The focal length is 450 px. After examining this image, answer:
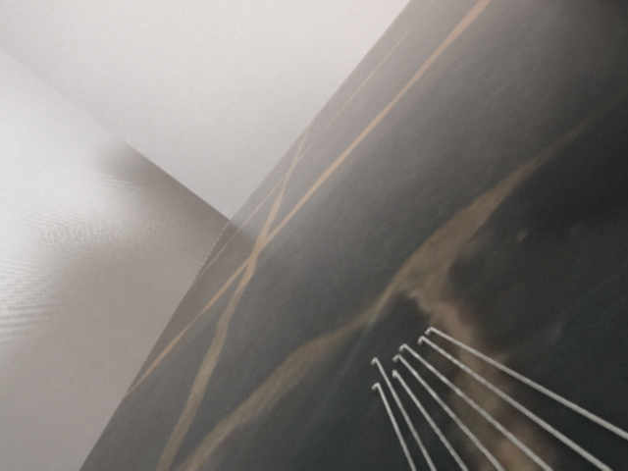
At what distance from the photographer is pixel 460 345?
0.272 metres

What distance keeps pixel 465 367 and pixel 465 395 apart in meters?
0.018

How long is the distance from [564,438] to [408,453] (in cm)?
8.9

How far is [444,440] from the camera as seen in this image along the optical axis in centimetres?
23.6

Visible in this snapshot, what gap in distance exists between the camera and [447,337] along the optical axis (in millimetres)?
287

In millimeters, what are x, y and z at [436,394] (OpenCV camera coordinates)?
(71, 92, 263)

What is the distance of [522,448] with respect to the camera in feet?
0.649

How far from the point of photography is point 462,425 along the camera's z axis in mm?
232

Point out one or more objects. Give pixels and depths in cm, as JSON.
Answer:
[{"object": "loose silver spokes", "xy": [587, 455], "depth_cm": 17.5}]

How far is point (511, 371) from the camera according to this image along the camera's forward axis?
0.229 metres

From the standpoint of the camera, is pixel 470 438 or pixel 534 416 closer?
pixel 534 416

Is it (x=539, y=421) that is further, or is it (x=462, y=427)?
(x=462, y=427)

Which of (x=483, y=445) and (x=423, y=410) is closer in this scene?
(x=483, y=445)

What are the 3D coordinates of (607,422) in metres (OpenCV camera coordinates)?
(0.112, 0.072, 0.178)

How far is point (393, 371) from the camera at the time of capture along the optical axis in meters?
0.310

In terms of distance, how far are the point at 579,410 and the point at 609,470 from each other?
0.026 metres

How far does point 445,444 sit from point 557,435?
6.0 cm

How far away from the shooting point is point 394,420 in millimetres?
278
